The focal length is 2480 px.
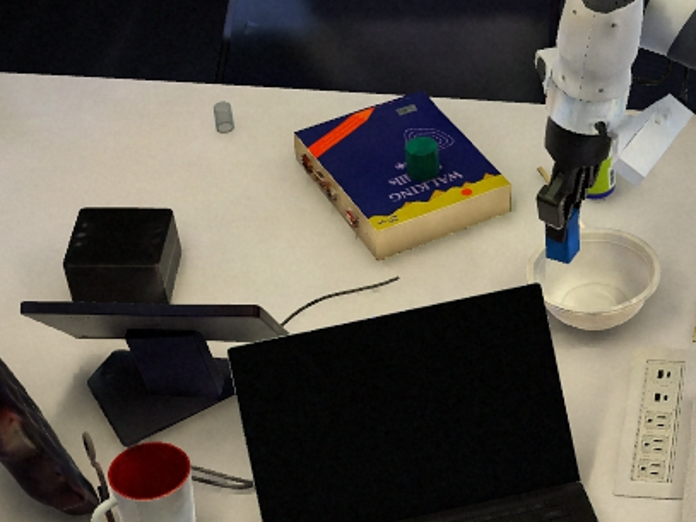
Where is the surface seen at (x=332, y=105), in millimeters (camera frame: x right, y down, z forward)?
(-20, -205, 3265)

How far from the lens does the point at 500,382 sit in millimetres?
2645

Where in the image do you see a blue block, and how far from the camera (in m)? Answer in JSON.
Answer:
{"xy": [566, 254], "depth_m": 2.836}

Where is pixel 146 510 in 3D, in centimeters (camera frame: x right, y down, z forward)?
(-20.9, 25.9, 256.8)

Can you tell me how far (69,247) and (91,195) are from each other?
0.207 metres

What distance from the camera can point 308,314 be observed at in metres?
2.935

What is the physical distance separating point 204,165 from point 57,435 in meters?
0.517

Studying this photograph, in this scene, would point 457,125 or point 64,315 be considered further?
point 457,125

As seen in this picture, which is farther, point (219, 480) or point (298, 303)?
point (298, 303)

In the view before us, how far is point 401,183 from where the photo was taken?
3042 millimetres

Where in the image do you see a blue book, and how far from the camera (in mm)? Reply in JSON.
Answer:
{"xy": [351, 146], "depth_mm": 3112}

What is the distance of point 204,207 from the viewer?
3.116 meters

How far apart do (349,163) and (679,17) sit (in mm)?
582

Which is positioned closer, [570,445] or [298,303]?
[570,445]

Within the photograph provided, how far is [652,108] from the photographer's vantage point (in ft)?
8.922

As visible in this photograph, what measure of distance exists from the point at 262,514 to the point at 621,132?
567 mm

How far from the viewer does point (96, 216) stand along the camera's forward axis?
300.6 cm

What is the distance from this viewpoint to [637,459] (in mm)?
2689

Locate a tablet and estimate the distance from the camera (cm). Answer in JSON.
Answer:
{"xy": [168, 336], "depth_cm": 275.3}

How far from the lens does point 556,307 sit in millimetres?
2812
